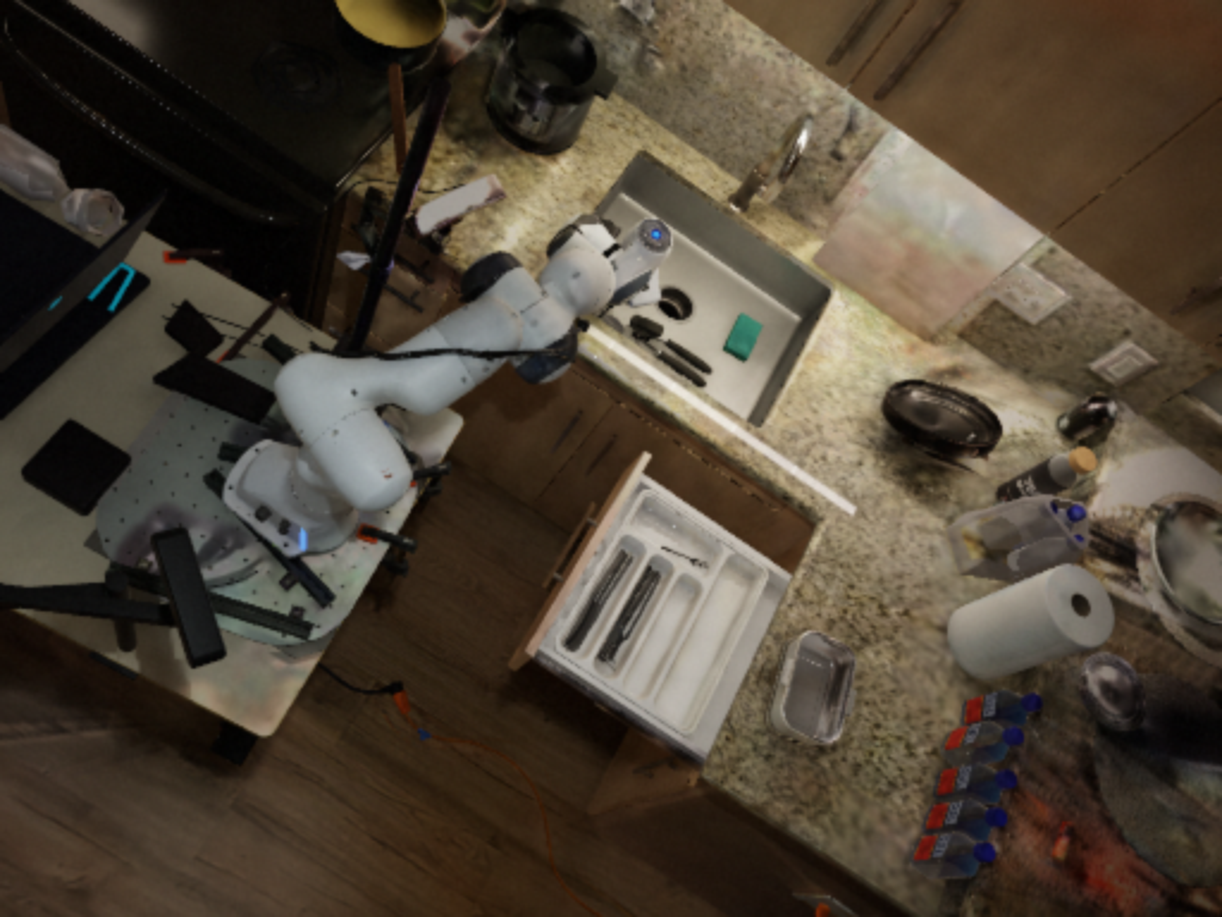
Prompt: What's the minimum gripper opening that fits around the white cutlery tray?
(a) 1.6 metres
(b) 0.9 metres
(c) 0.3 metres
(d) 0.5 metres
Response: (c)

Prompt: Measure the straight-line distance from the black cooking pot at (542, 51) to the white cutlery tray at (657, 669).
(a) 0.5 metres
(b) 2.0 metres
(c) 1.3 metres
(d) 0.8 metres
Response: (c)

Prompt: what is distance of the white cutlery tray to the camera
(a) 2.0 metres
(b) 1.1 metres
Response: (a)

